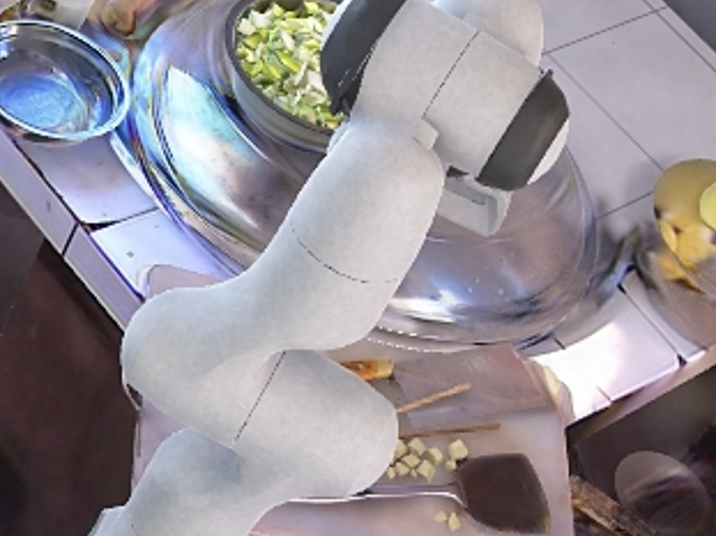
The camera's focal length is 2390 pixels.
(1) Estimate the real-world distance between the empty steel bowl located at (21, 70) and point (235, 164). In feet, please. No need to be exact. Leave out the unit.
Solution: 1
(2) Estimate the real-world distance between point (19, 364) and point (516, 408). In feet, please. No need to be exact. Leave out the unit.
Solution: 2
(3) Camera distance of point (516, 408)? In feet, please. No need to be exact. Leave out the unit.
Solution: 9
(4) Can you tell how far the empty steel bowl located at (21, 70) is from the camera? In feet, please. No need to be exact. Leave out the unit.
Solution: 9
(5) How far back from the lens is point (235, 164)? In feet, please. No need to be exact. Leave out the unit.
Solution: 9
